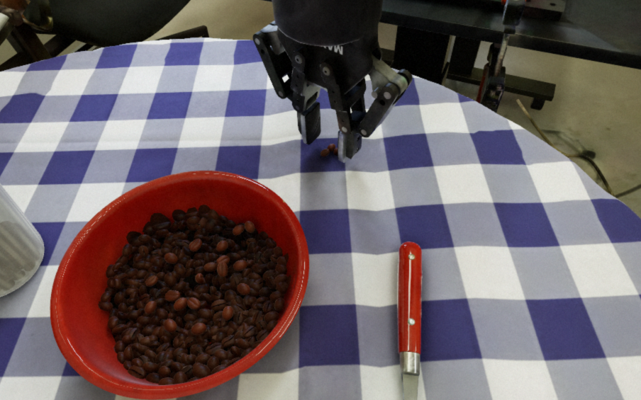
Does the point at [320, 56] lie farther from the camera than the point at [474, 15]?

No.

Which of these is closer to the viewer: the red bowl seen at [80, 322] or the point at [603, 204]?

The red bowl seen at [80, 322].

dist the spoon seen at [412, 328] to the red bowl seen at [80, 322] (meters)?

0.215 m.

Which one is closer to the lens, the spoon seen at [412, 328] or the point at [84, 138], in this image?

The spoon seen at [412, 328].

